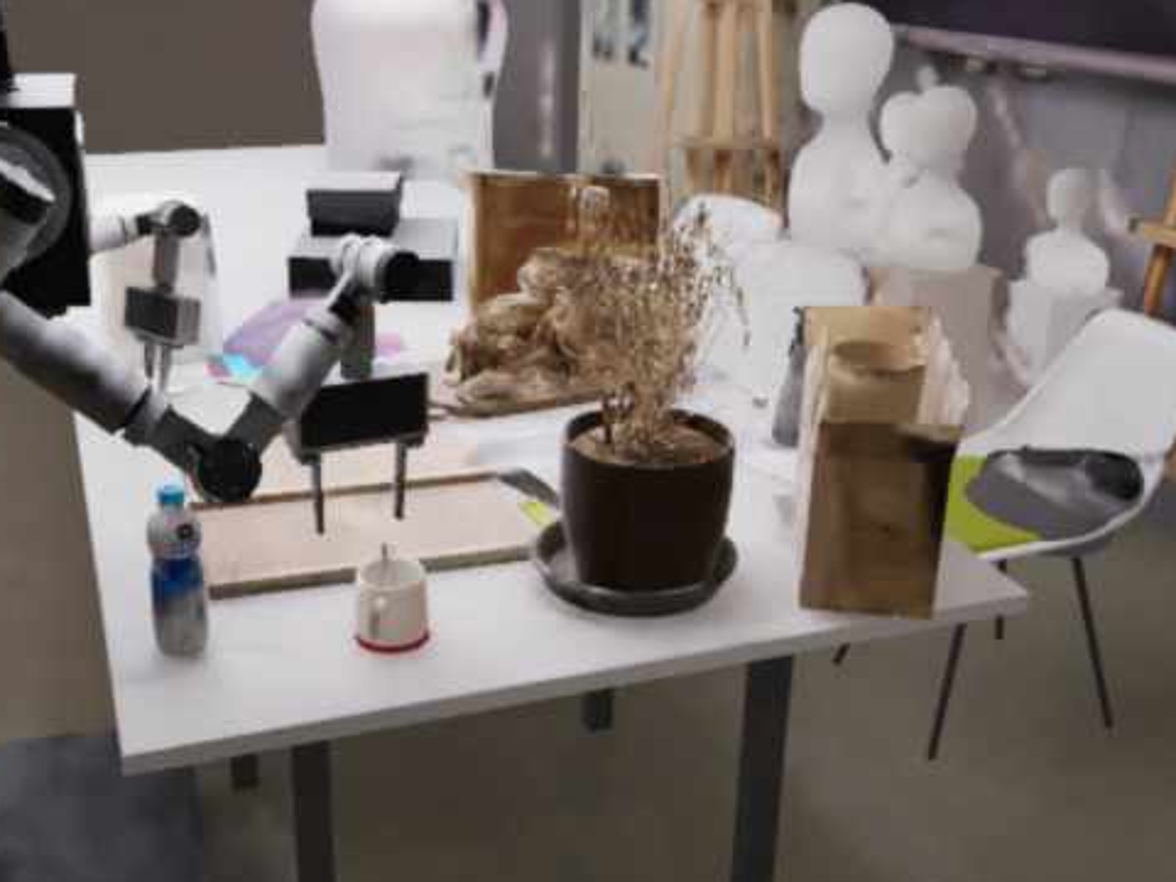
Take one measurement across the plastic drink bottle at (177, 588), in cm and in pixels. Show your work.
Actual size: about 18.3 cm
Edge pixels: (170, 507), (184, 656)
Apparent size = sqrt((184 - 170)^2 + (656 - 507)^2) = 150 px
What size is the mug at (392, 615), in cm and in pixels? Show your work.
Actual size: about 11.8 cm
Edge pixels: (392, 556), (392, 648)
Apparent size = 648 - 556 = 92 px
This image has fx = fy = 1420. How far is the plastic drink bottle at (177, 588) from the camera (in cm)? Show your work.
Depth = focal length * actual size / apparent size = 1420 * 18.3 / 150 = 173.2 cm
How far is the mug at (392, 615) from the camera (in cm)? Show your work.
Depth = focal length * actual size / apparent size = 1420 * 11.8 / 92 = 182.1 cm
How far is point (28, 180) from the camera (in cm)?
137.1
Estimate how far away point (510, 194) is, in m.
2.57
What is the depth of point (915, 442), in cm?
168.0
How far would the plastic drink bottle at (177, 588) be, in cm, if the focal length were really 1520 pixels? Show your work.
Depth = focal length * actual size / apparent size = 1520 * 18.3 / 150 = 185.4 cm
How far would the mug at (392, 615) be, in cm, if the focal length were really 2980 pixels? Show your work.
Depth = focal length * actual size / apparent size = 2980 * 11.8 / 92 = 382.2 cm
